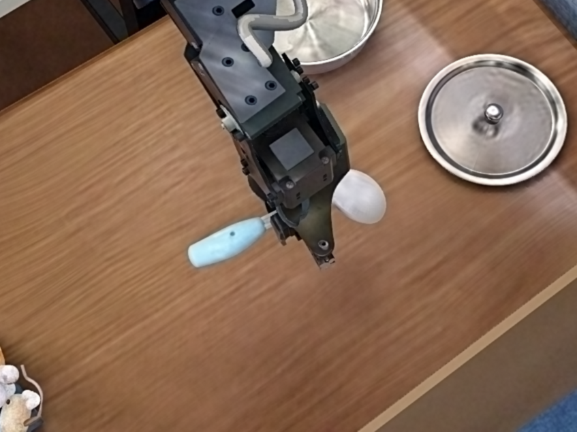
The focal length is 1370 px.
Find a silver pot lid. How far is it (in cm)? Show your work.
Location: (509, 100)
Endpoints: (417, 120), (567, 120)
Size in the image = 567 − 417 = 150 px
Real size ≈ 9.9 cm
Distance = focal length × real size / size in the image = 1370 × 9.9 / 150 = 90.4 cm
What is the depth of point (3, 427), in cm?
80.6
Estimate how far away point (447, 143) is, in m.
0.911
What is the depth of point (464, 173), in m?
0.900
